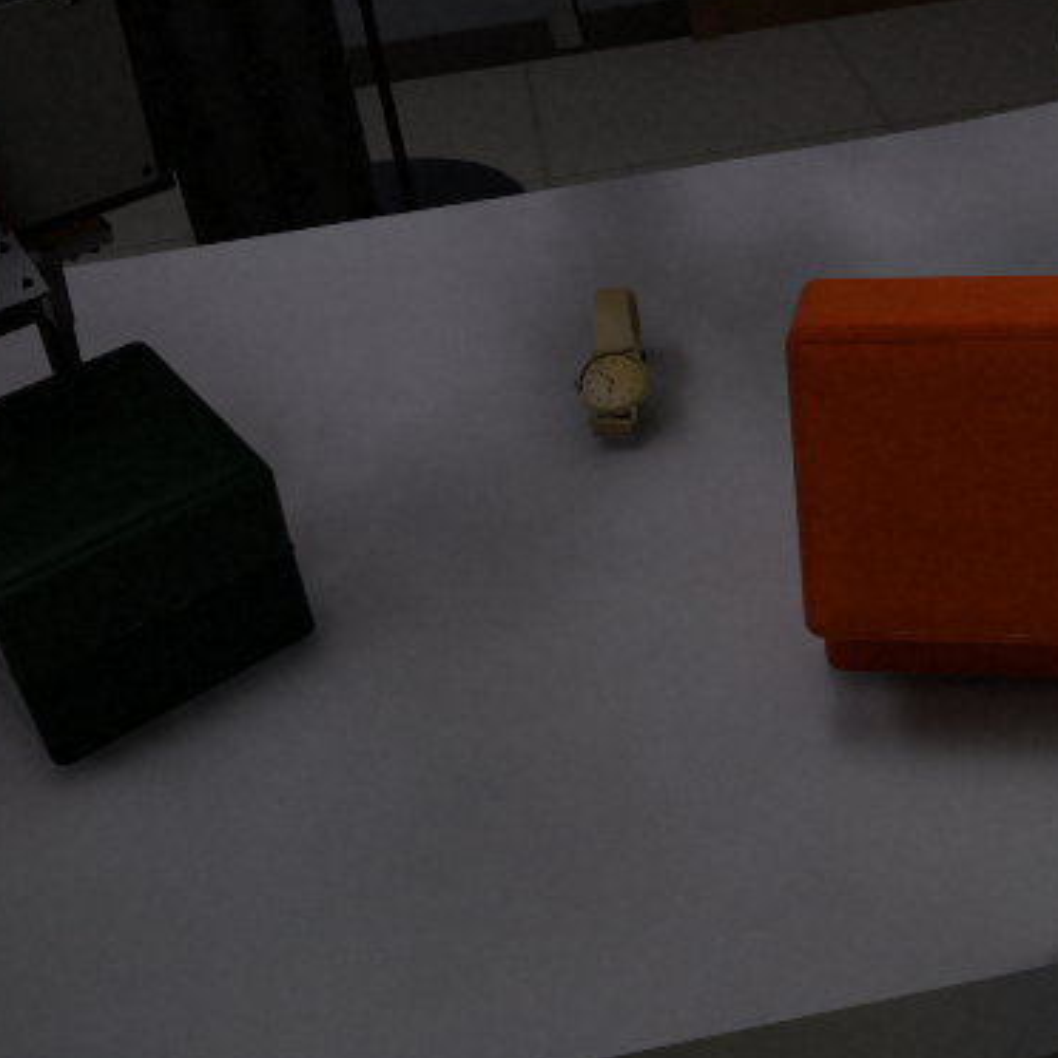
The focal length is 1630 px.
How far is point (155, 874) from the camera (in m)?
0.521
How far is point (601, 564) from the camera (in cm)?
63.4
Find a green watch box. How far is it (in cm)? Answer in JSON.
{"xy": [146, 598], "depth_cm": 55.7}
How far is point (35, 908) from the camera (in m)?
0.514
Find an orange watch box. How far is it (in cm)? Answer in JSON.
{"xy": [1005, 550], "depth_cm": 48.4}
